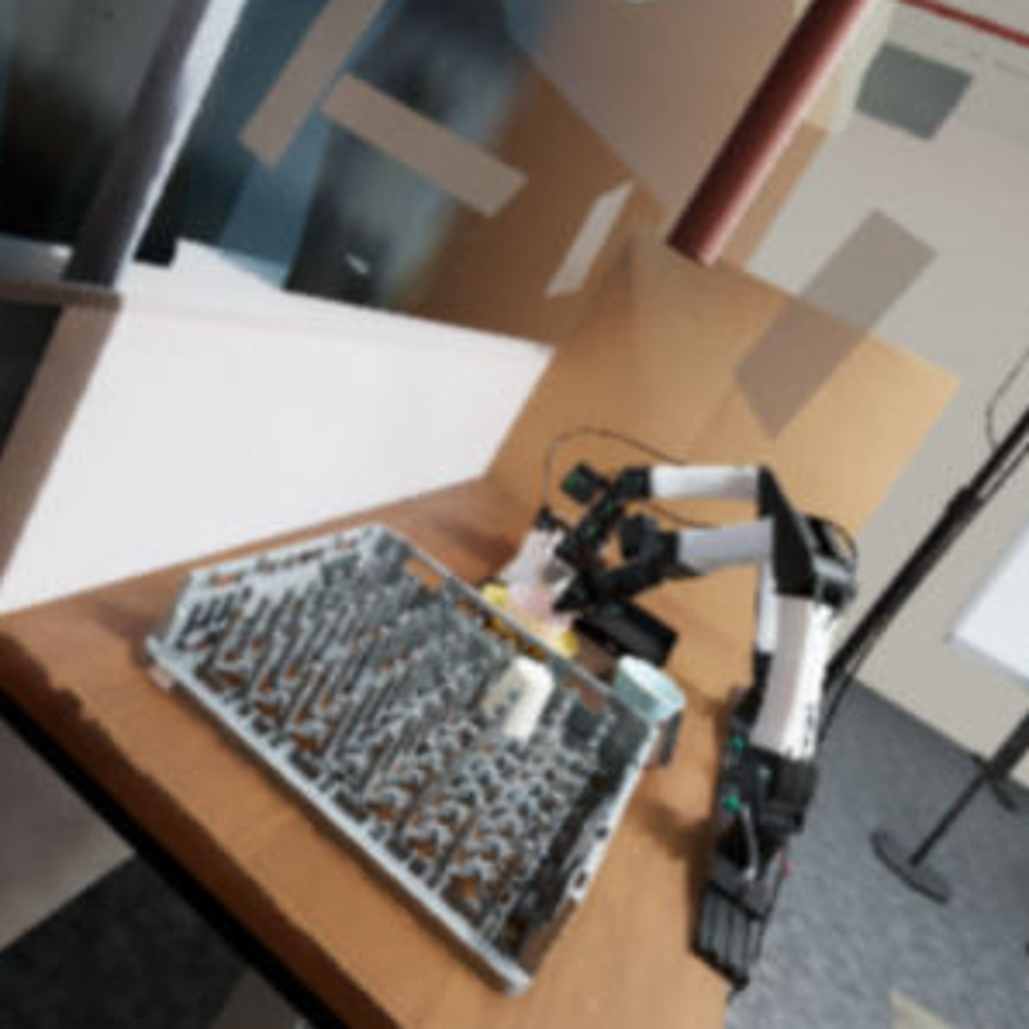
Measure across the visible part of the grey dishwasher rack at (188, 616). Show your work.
Actual size ≈ 51.0 cm
Edge pixels: (186, 573), (593, 870)
Size in the image = √((593 − 186)² + (870 − 573)²) = 504 px
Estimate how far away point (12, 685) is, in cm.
80.4
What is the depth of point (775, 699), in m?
1.114
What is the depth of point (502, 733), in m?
1.109
